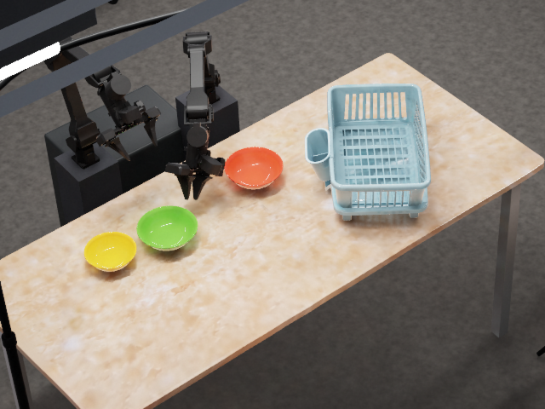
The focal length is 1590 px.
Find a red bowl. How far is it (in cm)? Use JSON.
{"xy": [242, 167], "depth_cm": 468.0}
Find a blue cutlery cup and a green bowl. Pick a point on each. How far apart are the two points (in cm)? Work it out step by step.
Blue cutlery cup: pixel (313, 153), depth ≈ 460.5 cm
Green bowl: pixel (169, 228), depth ≈ 451.0 cm
Gap across the image ≈ 46.5 cm
Depth gap = 460.5 - 451.0 = 9.5 cm
Distance = sqrt(gap across the image^2 + depth gap^2) = sqrt(46.5^2 + 9.5^2) = 47.5 cm
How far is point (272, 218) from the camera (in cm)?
454.1
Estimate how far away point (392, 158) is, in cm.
464.4
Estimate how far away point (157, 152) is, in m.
5.025
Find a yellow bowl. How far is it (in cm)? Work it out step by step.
Location: (106, 251)
Edges: (94, 266), (126, 234)
Span in the image = sqrt((126 - 94)^2 + (266 - 234)^2) = 45 px
Actual span ≈ 12.9 cm
Depth = focal length * actual span / span in the image = 1590 * 12.9 / 45 = 455.8 cm
